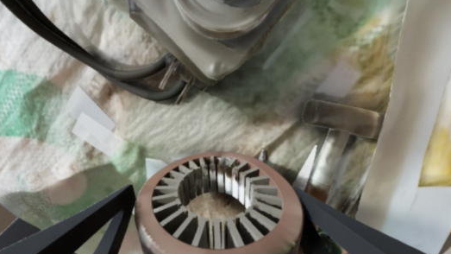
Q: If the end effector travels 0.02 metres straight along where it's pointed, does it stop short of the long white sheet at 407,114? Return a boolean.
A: true
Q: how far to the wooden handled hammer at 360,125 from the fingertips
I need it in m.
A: 0.117 metres
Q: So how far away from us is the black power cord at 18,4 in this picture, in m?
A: 0.091 metres
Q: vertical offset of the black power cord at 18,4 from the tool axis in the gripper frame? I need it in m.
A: 0.108 metres up
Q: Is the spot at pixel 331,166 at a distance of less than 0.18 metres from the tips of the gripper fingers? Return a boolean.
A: true
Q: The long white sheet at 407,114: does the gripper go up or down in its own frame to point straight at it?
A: up
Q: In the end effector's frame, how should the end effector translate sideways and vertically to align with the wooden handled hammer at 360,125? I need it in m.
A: 0.107 metres right, then 0.036 metres up
